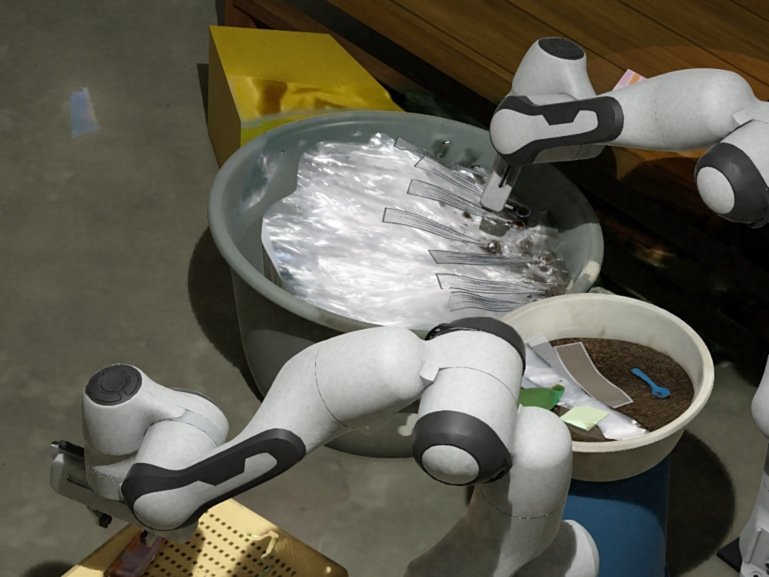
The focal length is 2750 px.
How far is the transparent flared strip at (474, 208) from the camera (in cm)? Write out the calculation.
Actual size ≈ 18.6 cm
Opposite edges: (409, 185), (525, 226)
Apparent size = √((525 − 409)² + (226 − 185)²) = 123 px
Distance = focal length × actual size ÷ apparent size = 2750 × 18.6 ÷ 123 = 415.9 cm
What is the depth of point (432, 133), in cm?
429.6
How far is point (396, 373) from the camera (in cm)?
315.3
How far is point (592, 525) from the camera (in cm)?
367.4
